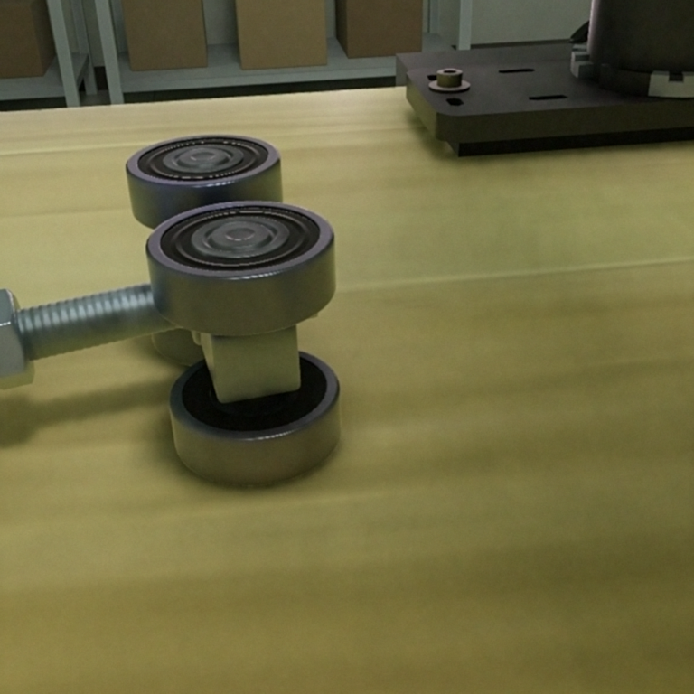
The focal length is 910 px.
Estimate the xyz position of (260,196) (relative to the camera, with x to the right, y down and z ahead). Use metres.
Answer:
(-0.019, -0.033, 0.202)

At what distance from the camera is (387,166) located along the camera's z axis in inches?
13.13

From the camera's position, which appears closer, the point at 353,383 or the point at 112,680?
the point at 112,680

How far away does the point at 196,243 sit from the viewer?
16.8 cm

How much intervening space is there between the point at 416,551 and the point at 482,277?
0.110m

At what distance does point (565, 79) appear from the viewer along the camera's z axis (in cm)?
36.2

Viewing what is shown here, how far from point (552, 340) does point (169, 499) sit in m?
0.103

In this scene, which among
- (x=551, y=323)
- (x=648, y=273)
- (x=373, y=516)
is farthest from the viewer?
(x=648, y=273)

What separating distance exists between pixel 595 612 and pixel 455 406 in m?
0.062

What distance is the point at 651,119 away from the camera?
0.336m

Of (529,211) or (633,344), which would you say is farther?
(529,211)

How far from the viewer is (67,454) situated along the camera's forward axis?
19.1 centimetres

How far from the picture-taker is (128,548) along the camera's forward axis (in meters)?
0.166

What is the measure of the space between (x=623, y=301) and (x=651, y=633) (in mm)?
114

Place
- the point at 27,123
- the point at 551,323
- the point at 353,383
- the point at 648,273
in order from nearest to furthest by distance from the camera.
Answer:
the point at 353,383, the point at 551,323, the point at 648,273, the point at 27,123

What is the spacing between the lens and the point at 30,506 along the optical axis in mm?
177

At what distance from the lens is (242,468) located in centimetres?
17.7

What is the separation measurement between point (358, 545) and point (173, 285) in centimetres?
5.7

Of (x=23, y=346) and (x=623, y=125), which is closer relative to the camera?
(x=23, y=346)

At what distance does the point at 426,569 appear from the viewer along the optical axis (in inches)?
6.29

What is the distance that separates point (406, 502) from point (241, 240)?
59 millimetres

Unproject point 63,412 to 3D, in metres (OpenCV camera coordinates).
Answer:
(-0.063, 0.015, 0.204)

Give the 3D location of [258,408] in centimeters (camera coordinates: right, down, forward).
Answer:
(-1.8, 1.2, 18.2)
